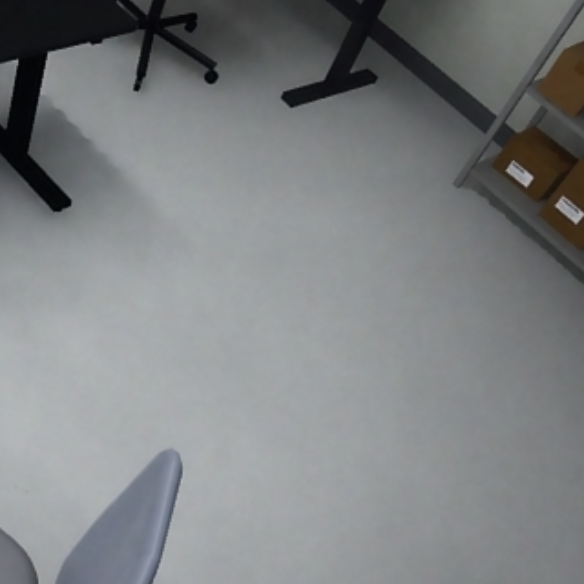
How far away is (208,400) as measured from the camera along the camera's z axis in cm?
278.1

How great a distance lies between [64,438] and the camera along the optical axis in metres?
2.493

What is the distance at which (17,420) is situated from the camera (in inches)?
97.33

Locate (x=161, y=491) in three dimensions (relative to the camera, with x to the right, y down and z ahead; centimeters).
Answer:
(-18.7, 28.4, 132.5)

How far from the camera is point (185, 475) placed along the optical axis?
2.569 metres

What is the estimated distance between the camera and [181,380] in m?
2.792

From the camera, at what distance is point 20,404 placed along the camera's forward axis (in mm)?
2511

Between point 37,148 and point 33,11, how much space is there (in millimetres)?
792

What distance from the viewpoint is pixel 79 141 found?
335.9cm

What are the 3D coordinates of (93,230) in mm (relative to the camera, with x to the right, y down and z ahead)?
(-658, -203, 3077)

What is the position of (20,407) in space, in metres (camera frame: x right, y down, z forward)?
(-0.739, 0.316, 2.504)

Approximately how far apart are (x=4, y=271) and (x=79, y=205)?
427mm

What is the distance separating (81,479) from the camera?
2.431 m

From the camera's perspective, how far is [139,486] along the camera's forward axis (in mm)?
1433
